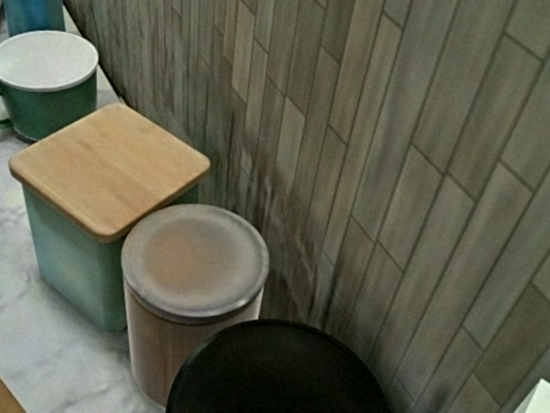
Q: What's the distance from my viewpoint to point [204, 63]? Answer in cm.
A: Approximately 54.2 cm.
Q: camera to the white mug lid seen at [40, 51] distance pls
Answer in cm.
A: Approximately 71.5 cm.
Q: In this image, is the green container seen at [27, 110] over 120 cm away from the camera? Reply YES or NO.
A: NO.
